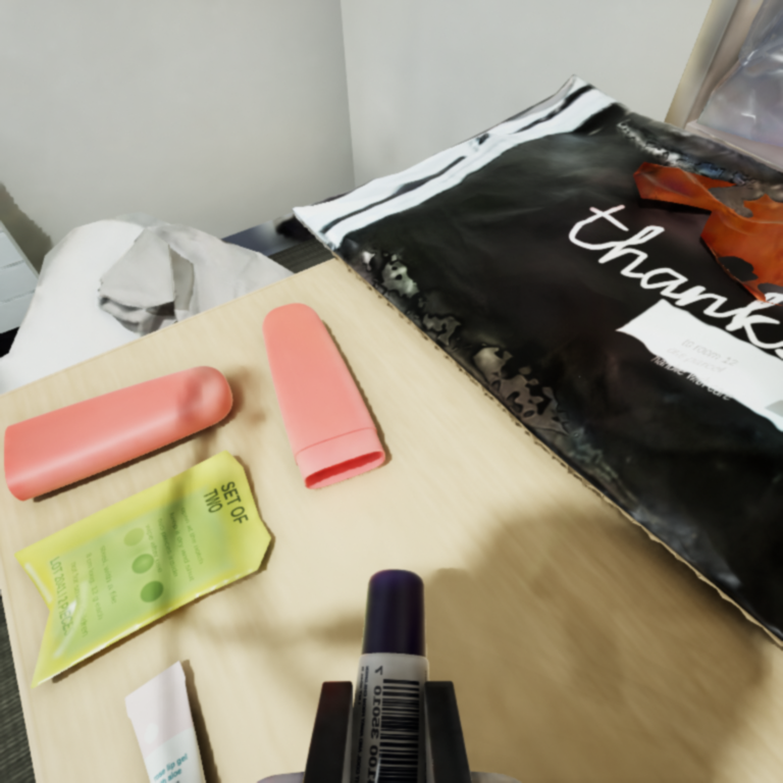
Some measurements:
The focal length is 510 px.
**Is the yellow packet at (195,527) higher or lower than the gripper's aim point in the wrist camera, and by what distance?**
1.5 centimetres up

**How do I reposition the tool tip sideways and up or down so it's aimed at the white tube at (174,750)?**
7.5 centimetres to the left / 4.6 centimetres down

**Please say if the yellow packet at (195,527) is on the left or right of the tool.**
left

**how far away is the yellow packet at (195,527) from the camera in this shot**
23.0 centimetres

